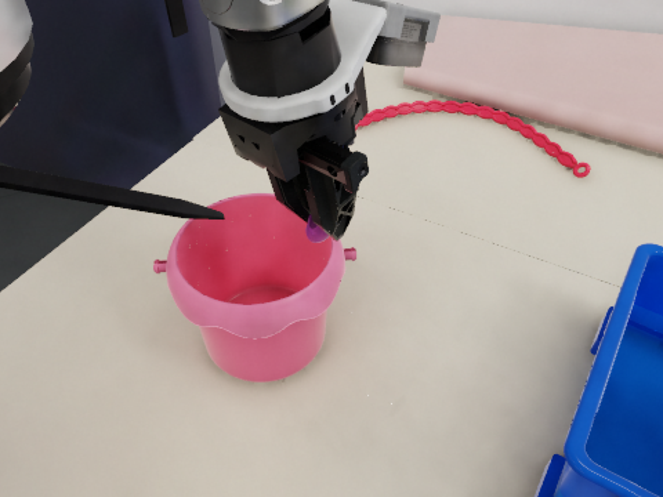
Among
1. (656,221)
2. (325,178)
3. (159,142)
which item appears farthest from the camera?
(159,142)

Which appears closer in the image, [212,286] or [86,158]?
[212,286]

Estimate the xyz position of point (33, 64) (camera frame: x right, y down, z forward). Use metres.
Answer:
(-0.746, -0.463, 1.402)

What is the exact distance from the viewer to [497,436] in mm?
374

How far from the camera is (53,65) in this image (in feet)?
4.488

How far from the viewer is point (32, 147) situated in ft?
5.486

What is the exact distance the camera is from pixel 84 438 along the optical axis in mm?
372

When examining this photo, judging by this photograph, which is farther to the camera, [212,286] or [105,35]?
[105,35]

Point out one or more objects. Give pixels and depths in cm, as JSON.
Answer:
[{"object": "pink rectangular slab", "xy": [589, 73], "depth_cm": 64.4}, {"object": "red curved strap", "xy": [502, 116], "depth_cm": 64.4}]

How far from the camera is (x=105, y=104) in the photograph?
1.366 meters

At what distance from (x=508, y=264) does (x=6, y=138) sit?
172.3 centimetres

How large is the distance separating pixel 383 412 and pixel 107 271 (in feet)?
0.865

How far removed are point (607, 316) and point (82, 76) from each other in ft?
4.300

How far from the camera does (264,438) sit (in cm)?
37.2

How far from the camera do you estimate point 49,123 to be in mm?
1545

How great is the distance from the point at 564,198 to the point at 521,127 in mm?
118

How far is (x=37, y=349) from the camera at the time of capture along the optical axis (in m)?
0.421

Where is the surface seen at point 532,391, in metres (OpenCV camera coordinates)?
(0.146, 0.104, 0.398)
